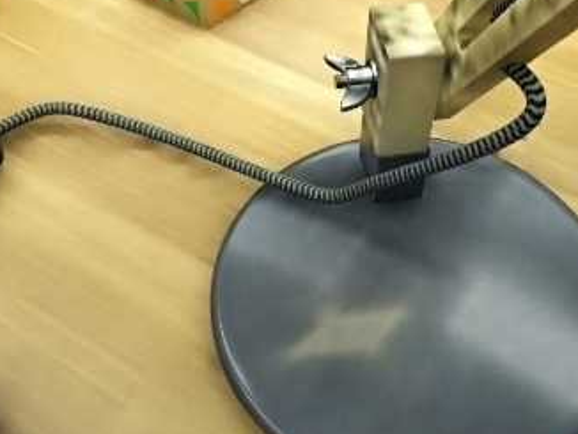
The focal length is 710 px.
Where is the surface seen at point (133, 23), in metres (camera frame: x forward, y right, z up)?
(0.363, -0.078, 0.099)

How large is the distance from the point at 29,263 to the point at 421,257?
0.144m

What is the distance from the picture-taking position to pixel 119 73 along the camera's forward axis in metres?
0.340

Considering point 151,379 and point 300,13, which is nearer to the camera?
point 151,379

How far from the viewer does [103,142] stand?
0.312 metres

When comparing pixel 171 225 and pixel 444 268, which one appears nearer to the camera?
pixel 444 268

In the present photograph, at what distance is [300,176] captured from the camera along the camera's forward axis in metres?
0.288

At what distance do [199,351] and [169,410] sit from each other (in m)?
0.021

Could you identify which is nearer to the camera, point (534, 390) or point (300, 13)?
point (534, 390)

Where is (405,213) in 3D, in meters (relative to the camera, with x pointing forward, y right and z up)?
(0.273, 0.045, 0.001)

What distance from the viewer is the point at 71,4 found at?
0.373 meters

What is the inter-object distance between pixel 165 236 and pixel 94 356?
0.052 m

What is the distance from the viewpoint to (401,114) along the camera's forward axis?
0.783 feet

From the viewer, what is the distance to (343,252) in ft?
0.862

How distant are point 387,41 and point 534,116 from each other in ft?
0.199

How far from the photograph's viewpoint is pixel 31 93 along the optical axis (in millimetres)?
332

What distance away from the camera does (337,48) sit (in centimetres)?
35.1

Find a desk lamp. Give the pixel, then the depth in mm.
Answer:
(500,379), 232 mm
